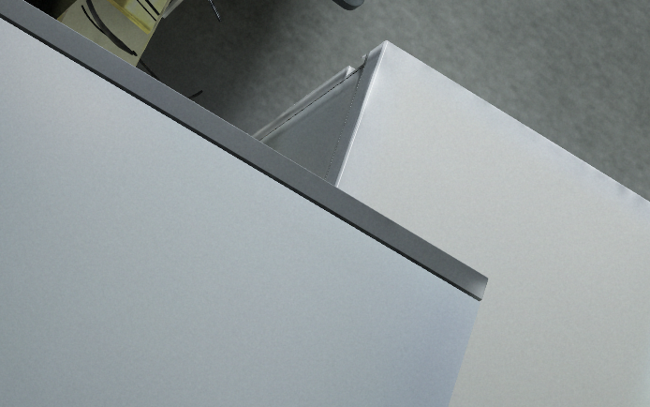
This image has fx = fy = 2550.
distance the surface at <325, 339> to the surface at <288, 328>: 3cm
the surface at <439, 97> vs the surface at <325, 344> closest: The surface at <325, 344>
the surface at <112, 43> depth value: 398cm
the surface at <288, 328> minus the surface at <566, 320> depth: -80cm
